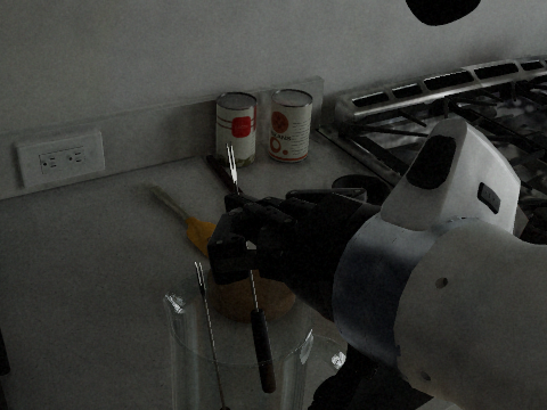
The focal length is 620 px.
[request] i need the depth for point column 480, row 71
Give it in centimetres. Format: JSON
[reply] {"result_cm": 135.3}
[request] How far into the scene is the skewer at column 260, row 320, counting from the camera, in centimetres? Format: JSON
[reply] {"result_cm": 50.1}
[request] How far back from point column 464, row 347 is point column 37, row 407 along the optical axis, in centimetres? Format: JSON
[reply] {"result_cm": 40.2}
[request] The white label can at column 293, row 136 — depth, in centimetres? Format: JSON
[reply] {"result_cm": 106.8}
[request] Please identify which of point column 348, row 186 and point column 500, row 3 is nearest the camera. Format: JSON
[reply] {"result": "point column 348, row 186"}
